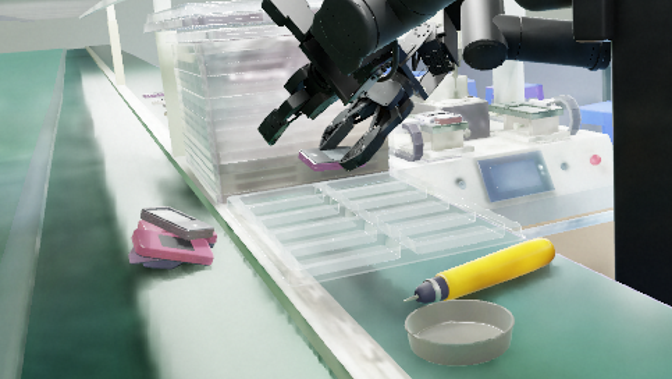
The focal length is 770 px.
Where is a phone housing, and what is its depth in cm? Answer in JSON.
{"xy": [326, 162], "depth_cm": 122.6}
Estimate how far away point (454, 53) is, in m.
1.29
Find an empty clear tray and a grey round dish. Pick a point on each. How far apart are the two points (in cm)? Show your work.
Empty clear tray: at (277, 226), depth: about 118.2 cm
Grey round dish: at (438, 337), depth: about 76.0 cm
Gap across the image: about 23.7 cm
Depth gap = 118.2 - 76.0 = 42.2 cm
Distance = sqrt(gap across the image^2 + depth gap^2) = sqrt(23.7^2 + 42.2^2) = 48.4 cm
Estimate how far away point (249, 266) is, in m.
1.09
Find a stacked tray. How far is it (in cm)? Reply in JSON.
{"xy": [238, 165], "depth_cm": 133.5}
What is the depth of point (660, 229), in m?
0.95
